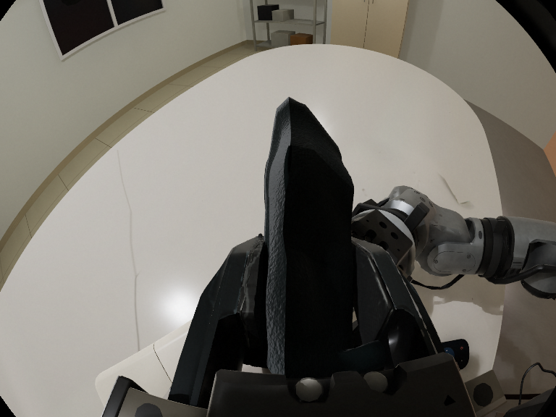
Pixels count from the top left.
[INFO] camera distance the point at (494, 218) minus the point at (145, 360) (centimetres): 8.1
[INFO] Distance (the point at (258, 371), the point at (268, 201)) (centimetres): 7.1
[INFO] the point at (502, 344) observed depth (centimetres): 70.2
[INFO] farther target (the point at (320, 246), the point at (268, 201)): point at (268, 201)
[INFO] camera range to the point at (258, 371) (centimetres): 7.7
